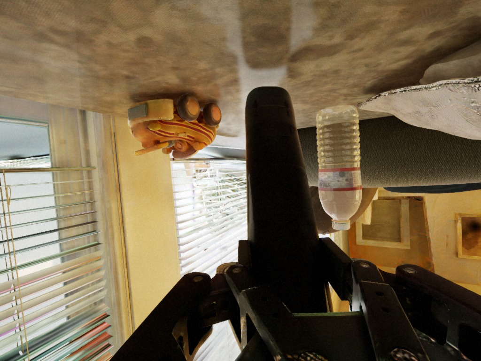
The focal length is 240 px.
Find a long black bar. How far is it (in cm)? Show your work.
Location: (268, 196)
Opposite edges: (247, 209), (310, 196)
Span in pixels = sqrt((310 - 247)^2 + (209 - 196)^2) = 64 px
True span ≈ 4.7 cm
Distance = focal length * true span / span in pixels = 240 * 4.7 / 64 = 17.6 cm
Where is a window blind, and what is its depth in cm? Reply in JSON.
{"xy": [58, 334], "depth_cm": 36.0}
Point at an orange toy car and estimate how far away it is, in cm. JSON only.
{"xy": [157, 130], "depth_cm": 26.0}
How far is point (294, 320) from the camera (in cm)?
7.5
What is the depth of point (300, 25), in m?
0.154
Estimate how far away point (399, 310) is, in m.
0.078
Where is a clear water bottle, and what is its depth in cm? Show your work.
Location: (345, 131)
Opposite edges: (337, 105), (341, 222)
Span in pixels = sqrt((341 - 337)^2 + (222 - 105)^2) = 117 px
True span ≈ 17.9 cm
Distance = focal length * true span / span in pixels = 240 * 17.9 / 117 = 36.7 cm
